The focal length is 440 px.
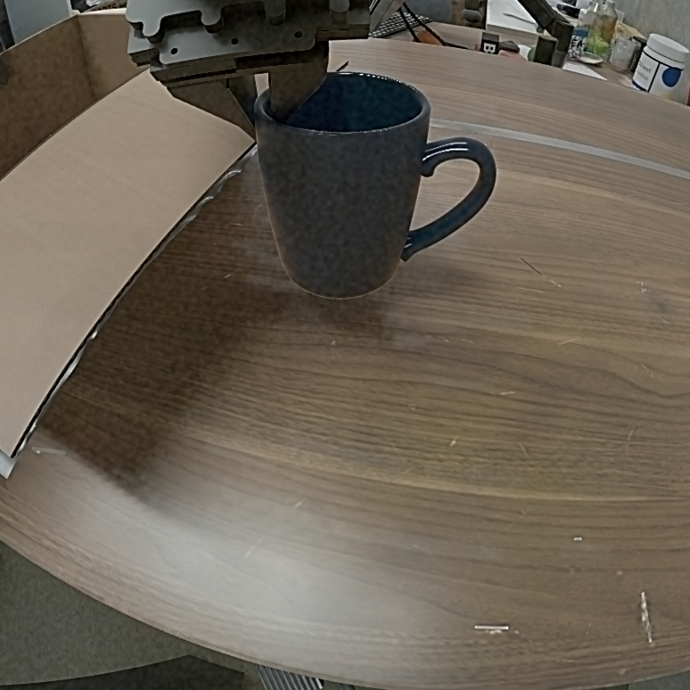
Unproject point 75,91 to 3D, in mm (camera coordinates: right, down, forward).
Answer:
(-300, -251, 353)

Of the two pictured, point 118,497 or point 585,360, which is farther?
point 585,360

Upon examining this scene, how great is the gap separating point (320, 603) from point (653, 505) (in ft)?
0.62

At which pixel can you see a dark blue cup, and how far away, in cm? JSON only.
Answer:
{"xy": [322, 185], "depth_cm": 17.5}

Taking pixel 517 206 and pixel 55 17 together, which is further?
pixel 55 17

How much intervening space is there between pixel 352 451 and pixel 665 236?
33.4 cm

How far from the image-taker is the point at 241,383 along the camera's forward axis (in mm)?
256

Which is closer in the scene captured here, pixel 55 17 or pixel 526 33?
pixel 526 33

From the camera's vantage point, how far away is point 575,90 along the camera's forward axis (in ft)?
1.56

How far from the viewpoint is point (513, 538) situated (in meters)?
0.20

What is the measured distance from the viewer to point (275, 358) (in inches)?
10.43

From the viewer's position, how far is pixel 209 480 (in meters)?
0.23

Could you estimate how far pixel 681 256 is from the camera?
0.990 ft

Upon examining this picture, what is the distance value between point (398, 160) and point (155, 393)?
0.19 meters

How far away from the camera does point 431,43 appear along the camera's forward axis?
85.0 cm

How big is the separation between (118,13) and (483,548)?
49.7 cm

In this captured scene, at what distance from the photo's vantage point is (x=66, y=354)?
0.14 meters

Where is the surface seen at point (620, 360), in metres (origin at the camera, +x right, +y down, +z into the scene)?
(0.181, 0.016, 0.253)
